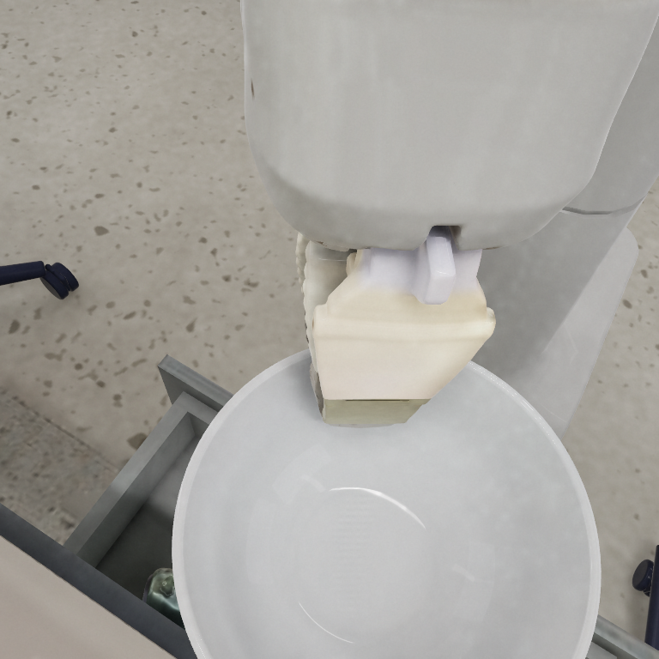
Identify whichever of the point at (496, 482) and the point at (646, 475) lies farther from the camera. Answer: point at (646, 475)
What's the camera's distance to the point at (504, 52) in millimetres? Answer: 104
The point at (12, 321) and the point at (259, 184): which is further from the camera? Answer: point at (259, 184)
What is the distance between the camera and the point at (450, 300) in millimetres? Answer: 149
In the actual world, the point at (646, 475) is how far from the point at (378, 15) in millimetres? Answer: 1342
